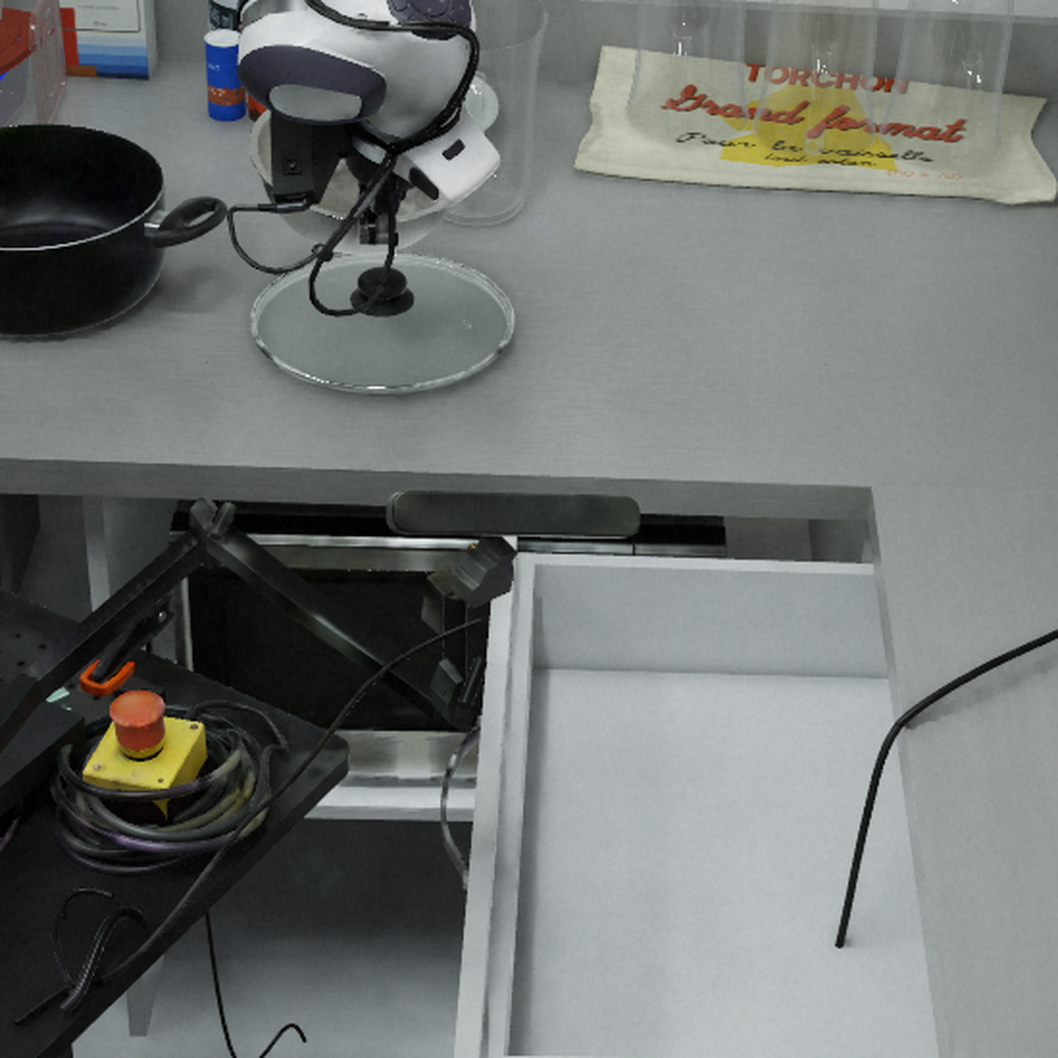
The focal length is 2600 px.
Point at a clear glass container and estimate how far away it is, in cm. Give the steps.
Pixel: (697, 83)
Edge pixels: (636, 35), (743, 35)
Size in pixels = 743 - 636 = 107 px
Real size ≈ 11.5 cm
Distance from the camera = focal length × real size / size in pixels = 2600 × 11.5 / 107 = 279.4 cm
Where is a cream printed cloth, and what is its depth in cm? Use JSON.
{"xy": [872, 168], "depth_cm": 281.5}
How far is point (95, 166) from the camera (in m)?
2.564
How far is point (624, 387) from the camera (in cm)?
242.4
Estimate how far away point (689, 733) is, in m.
2.311
